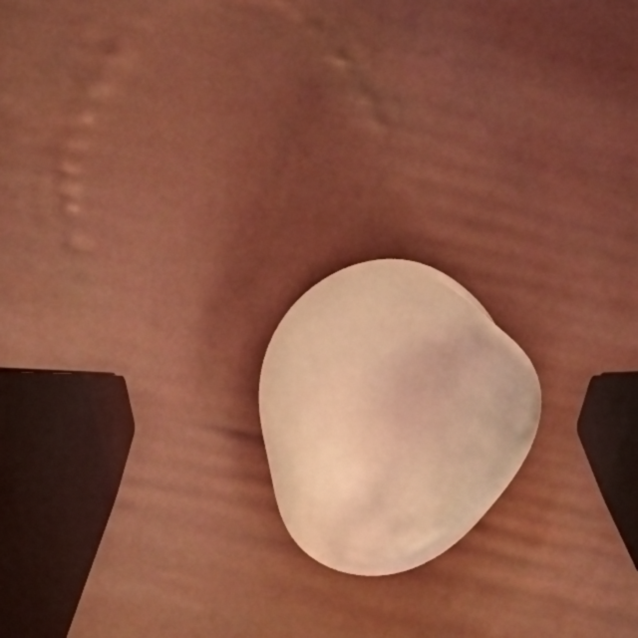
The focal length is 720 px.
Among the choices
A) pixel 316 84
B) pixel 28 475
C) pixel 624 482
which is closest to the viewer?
pixel 28 475

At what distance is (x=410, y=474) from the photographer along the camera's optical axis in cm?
10.4

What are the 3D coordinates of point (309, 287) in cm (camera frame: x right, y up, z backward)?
(-0.2, 0.6, -13.4)

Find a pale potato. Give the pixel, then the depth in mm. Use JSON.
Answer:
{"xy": [436, 385], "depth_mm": 102}

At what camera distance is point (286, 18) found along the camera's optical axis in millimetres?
128

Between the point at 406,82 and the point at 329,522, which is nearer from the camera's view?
the point at 329,522

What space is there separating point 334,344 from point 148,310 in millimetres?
43

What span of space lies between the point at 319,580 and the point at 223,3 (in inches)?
4.32

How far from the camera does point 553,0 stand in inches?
5.02

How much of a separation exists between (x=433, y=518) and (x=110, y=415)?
0.049 m

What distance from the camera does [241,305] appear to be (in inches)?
5.31

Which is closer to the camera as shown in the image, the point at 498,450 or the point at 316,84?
the point at 498,450

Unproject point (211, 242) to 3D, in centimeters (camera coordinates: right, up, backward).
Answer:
(-2.0, 1.4, -13.3)

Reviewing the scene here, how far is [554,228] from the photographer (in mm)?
133

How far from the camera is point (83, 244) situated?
133 millimetres

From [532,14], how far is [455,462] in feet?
0.264

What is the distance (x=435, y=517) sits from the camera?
4.22 inches

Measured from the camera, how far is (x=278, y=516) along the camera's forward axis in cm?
14.1
